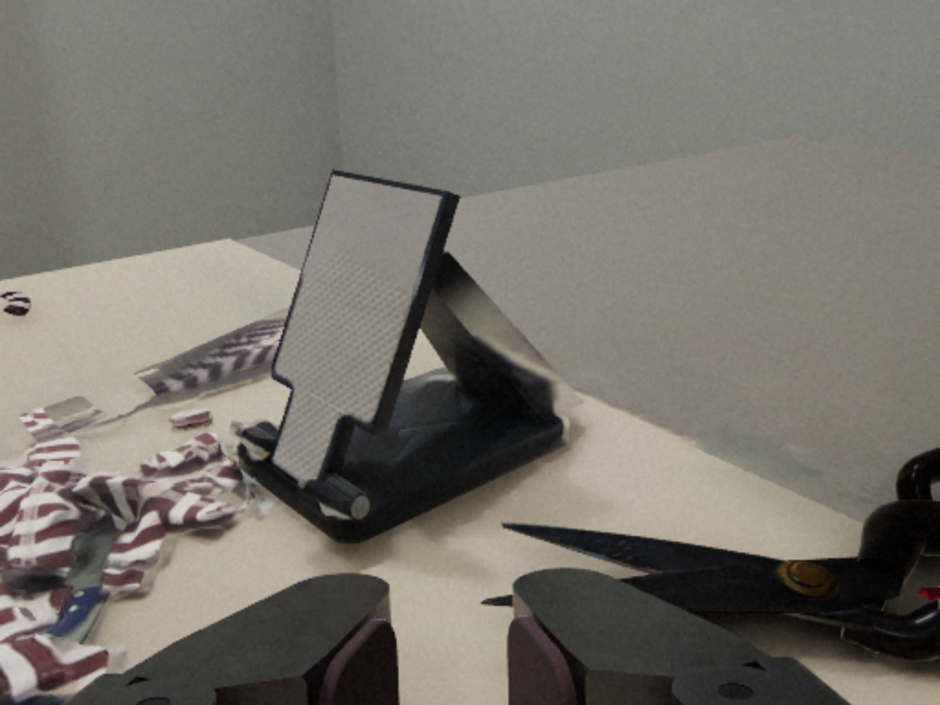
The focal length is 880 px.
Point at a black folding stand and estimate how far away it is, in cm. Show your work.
Pixel: (336, 351)
Opposite edges: (235, 436), (481, 288)
Size in pixels = √((481 - 235)² + (436 - 288)²) = 287 px
Physical size ≈ 10.5 cm
Distance from the camera = focal length × physical size / size in pixels = 880 × 10.5 / 287 = 32.2 cm
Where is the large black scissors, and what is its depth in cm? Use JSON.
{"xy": [909, 522], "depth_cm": 26.6}
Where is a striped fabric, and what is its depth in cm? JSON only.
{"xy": [206, 364], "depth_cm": 42.8}
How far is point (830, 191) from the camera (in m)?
0.80
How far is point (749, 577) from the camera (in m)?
0.25
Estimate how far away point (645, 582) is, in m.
0.24
